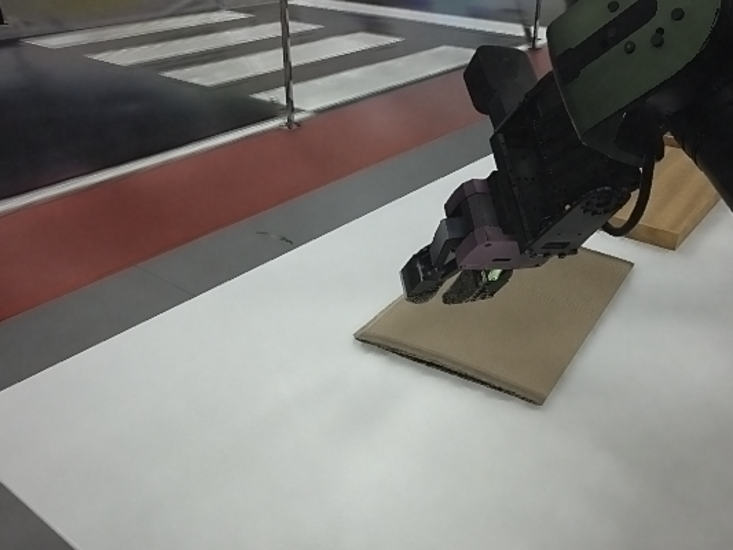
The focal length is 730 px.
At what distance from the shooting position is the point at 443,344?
2.403ft

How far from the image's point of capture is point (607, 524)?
54.5 cm

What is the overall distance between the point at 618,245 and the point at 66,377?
2.261ft

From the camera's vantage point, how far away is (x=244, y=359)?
73.5 cm

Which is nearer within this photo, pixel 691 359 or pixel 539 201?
pixel 539 201

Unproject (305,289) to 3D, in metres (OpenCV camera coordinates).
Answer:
(-0.071, 0.017, 0.860)

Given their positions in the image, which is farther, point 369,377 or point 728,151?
point 369,377

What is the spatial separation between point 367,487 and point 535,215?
0.251 metres

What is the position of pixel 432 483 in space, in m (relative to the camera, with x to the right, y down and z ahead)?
(0.053, 0.168, 0.584)

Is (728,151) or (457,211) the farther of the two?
(457,211)

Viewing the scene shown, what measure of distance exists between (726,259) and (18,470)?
83.9 centimetres

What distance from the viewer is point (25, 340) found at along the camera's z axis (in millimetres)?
2223

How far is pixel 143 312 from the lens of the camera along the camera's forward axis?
7.722 feet

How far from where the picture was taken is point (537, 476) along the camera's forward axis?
0.590 metres

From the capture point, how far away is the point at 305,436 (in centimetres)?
63.4

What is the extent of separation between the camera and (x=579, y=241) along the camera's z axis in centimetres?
50.1

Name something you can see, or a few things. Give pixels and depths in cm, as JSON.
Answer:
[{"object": "wooden tray", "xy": [710, 201], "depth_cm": 104.7}]

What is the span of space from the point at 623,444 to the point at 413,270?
0.237m
